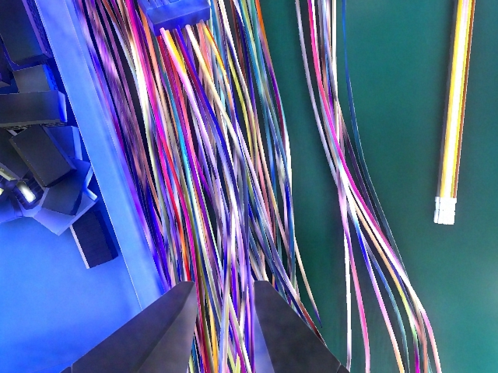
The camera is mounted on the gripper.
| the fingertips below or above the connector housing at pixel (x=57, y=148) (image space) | below |
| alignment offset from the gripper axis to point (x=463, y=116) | right by 4 inches, then up by 1 inch |
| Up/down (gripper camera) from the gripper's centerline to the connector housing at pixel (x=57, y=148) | up |
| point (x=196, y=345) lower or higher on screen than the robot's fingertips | lower |
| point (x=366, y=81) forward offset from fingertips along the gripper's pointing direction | 3 inches |
